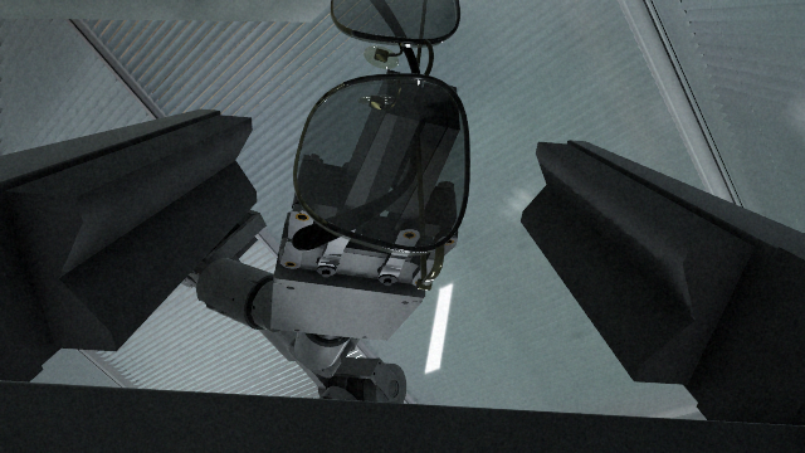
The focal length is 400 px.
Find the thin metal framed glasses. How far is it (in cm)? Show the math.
Pixel: (383, 164)
Edges: (299, 142), (470, 145)
Apparent size = sqrt((470 - 299)**2 + (145 - 142)**2) = 171 px
Physical size ~ 4.8 cm
Distance = focal length * physical size / apparent size = 400 * 4.8 / 171 = 11.2 cm
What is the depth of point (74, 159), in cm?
5.2
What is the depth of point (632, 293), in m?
0.060
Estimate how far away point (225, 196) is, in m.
0.086
